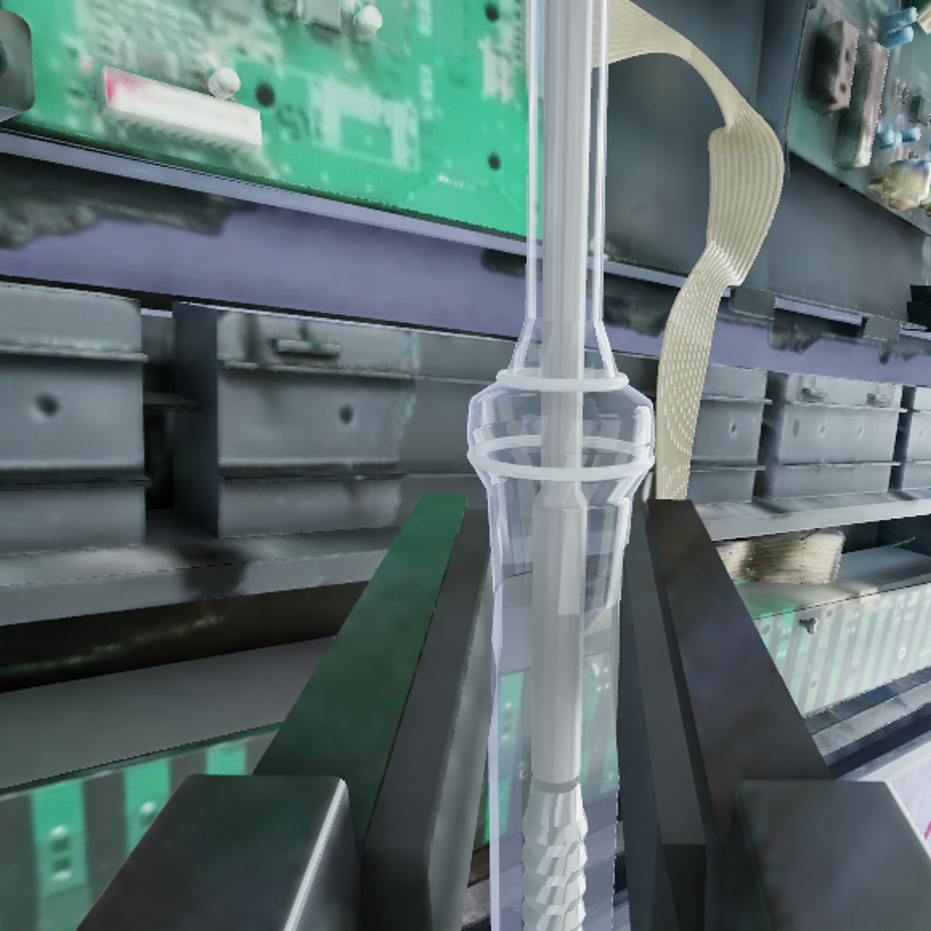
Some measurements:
Find: distance between gripper tips and the beige ribbon cable seen at (x=752, y=153). Around 21.5 cm, I'd say.
